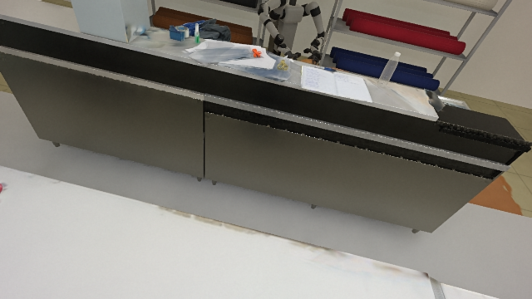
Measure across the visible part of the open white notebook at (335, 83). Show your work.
Physical size ≈ 41.9 cm
Opposite edges: (301, 76), (368, 90)
Size in the image = √((368 − 301)² + (90 − 76)²) = 68 px
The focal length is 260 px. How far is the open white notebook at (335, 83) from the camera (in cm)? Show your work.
Depth = focal length × physical size ÷ size in the image = 260 × 41.9 ÷ 68 = 160.2 cm
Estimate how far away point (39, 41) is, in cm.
168.2
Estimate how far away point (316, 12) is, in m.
2.31
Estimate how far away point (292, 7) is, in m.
2.25
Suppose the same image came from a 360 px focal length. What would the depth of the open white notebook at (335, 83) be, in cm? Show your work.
Depth = focal length × physical size ÷ size in the image = 360 × 41.9 ÷ 68 = 221.8 cm
